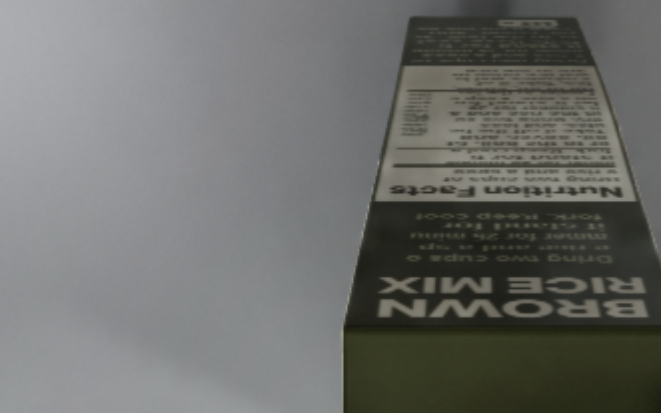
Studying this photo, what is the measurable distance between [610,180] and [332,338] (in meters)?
0.17

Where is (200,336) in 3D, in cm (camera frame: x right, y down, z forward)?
(-2.7, 2.7, 37.9)

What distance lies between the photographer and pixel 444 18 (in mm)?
326

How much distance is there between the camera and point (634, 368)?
16.0 cm

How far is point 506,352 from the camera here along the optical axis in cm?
16.1

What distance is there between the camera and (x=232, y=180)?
0.37 meters

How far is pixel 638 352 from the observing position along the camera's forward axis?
160 mm

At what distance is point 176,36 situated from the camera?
1.188 feet

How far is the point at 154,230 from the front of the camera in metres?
0.37

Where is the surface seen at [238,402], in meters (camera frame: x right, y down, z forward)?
(-0.019, 0.041, 0.382)

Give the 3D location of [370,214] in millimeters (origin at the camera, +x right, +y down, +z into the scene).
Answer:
(4, 1, 198)

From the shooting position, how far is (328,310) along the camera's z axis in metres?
0.38

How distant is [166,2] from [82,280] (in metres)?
0.06

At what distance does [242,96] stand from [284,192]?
0.02 m

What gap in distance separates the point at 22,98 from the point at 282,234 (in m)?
0.06

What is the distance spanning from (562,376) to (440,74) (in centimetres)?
11.6

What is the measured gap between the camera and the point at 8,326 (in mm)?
381

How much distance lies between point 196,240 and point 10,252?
0.04 metres
